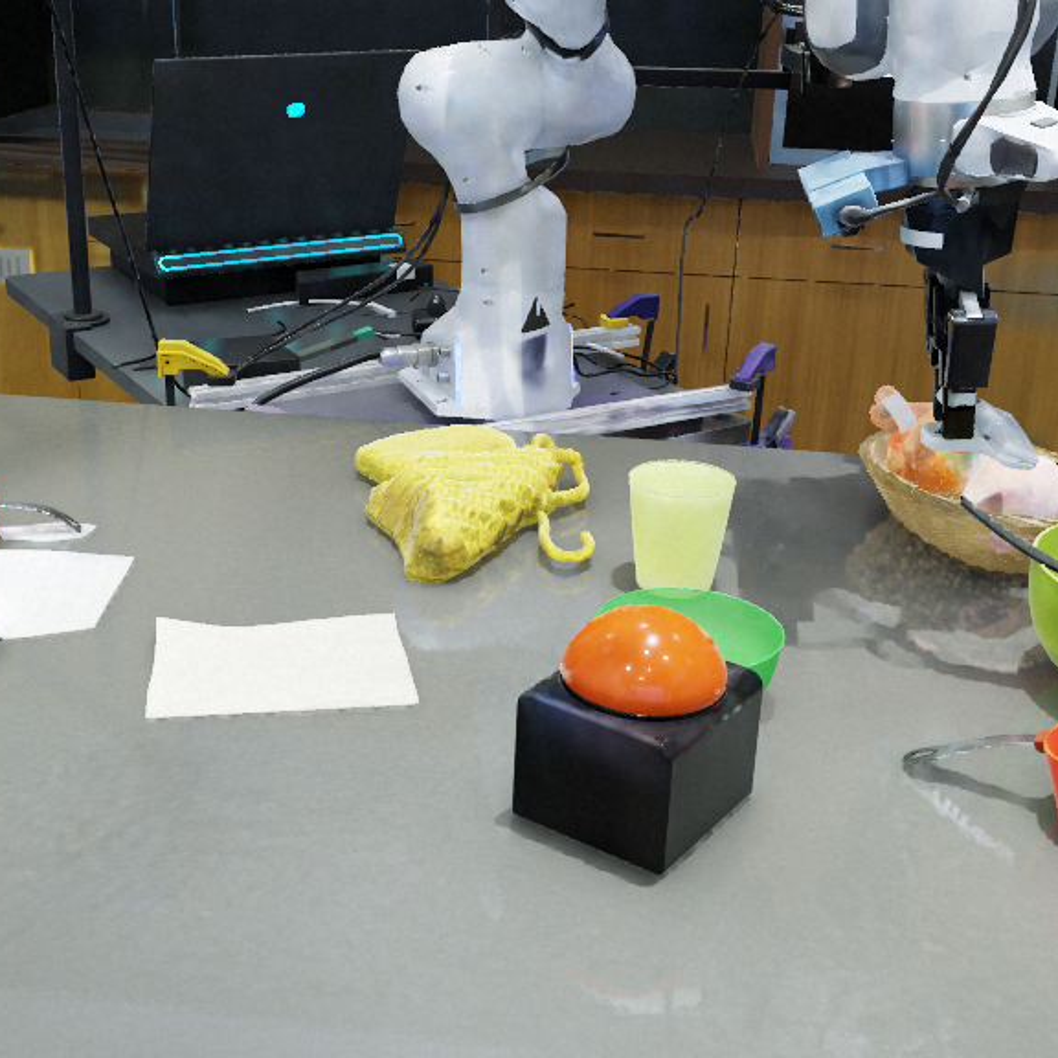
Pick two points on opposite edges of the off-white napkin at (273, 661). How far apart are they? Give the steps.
Actual span ≈ 16.5 cm
Edges: (154, 667), (405, 655)
Span in the image = sqrt((405 - 154)^2 + (667 - 655)^2) = 251 px
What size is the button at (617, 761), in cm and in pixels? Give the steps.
Actual span ≈ 13.3 cm
Edges: (555, 831), (719, 650)
Span in the image = sqrt((719 - 555)^2 + (831 - 650)^2) = 244 px
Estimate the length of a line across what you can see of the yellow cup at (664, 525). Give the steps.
Actual span ≈ 6.7 cm
Edges: (631, 525), (725, 525)
Span in the image = 725 - 631 = 94 px
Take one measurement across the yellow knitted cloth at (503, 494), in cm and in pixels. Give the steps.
Actual span ≈ 19.4 cm
Edges: (367, 515), (587, 482)
Span in the image = sqrt((587 - 367)^2 + (515 - 482)^2) = 222 px
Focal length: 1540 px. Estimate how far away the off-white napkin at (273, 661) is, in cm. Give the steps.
Depth = focal length * actual span / span in the image = 1540 * 16.5 / 251 = 101.2 cm
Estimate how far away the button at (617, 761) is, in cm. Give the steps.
Depth = focal length * actual span / span in the image = 1540 * 13.3 / 244 = 83.9 cm
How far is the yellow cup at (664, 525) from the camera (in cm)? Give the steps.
Depth = focal length * actual span / span in the image = 1540 * 6.7 / 94 = 109.8 cm
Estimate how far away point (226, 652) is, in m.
1.026
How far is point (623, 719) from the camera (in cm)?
79.9
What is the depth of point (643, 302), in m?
1.995
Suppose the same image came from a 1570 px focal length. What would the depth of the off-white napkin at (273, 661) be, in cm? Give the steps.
Depth = focal length * actual span / span in the image = 1570 * 16.5 / 251 = 103.2 cm
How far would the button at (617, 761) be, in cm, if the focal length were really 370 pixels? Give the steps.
Depth = focal length * actual span / span in the image = 370 * 13.3 / 244 = 20.2 cm
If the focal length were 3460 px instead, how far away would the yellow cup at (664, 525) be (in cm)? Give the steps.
Depth = focal length * actual span / span in the image = 3460 * 6.7 / 94 = 246.6 cm
